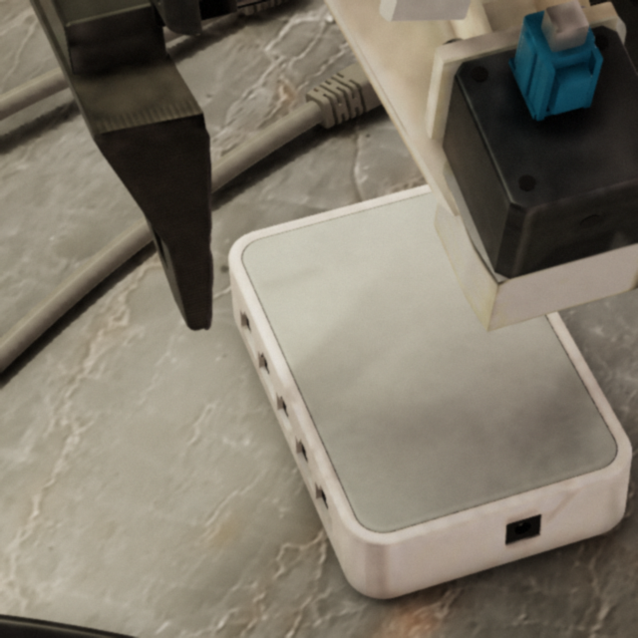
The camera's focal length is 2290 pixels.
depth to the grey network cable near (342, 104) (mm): 621
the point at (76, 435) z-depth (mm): 558
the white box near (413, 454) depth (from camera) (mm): 523
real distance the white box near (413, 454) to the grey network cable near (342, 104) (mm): 133
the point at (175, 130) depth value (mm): 444
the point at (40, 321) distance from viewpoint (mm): 576
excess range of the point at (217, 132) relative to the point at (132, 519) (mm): 87
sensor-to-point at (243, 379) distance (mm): 568
